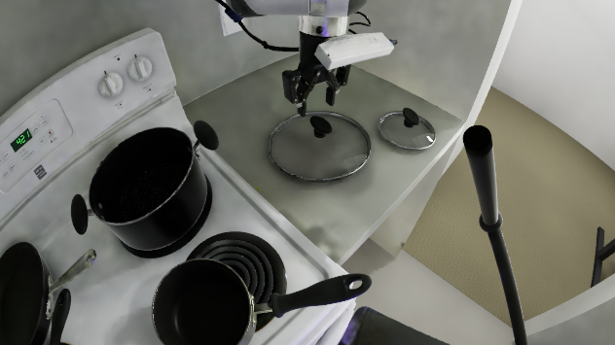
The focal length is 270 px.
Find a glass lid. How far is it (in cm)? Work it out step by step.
Location: (336, 140)
Opposite edges: (267, 146), (371, 146)
Size in the image = 371 - 267 = 104 px
True size: about 22.8 cm
Depth = focal length * true size / size in the image = 270 * 22.8 / 104 = 59.2 cm
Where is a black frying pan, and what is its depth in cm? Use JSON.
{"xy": [46, 277], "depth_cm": 28.4}
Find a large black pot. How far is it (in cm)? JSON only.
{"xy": [125, 166], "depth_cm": 45.5}
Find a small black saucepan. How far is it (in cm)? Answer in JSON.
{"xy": [207, 291], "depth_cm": 37.3}
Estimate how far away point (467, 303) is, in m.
1.25
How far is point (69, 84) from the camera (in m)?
0.33
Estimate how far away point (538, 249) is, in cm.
146.7
